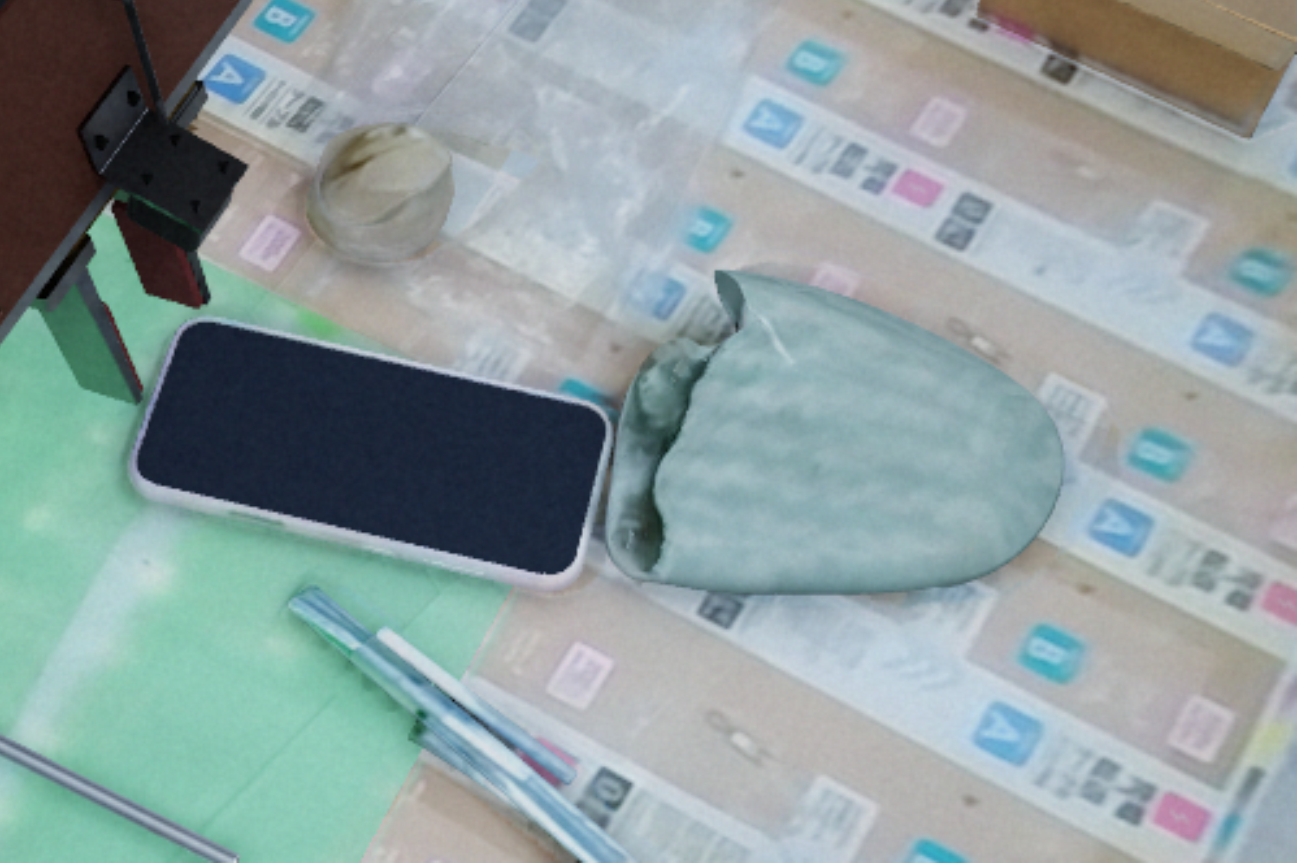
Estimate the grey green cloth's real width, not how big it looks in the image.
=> 6.4 in.
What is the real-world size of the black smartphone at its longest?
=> 6.5 in.
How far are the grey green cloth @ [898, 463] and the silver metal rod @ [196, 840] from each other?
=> 10.9 in.
